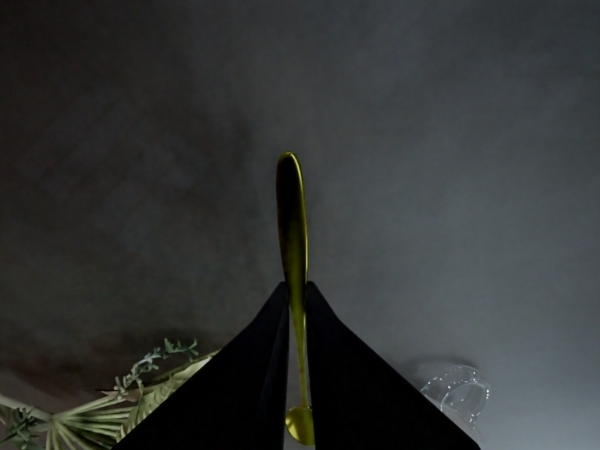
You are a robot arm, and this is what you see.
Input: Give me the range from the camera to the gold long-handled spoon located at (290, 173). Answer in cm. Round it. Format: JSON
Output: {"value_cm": 8}
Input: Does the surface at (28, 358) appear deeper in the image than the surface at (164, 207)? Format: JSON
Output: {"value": true}
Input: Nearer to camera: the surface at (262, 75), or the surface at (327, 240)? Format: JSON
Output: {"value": "surface at (262, 75)"}
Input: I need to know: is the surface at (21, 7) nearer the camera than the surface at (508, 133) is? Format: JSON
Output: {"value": true}
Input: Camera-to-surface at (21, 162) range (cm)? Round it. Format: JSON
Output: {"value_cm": 12}
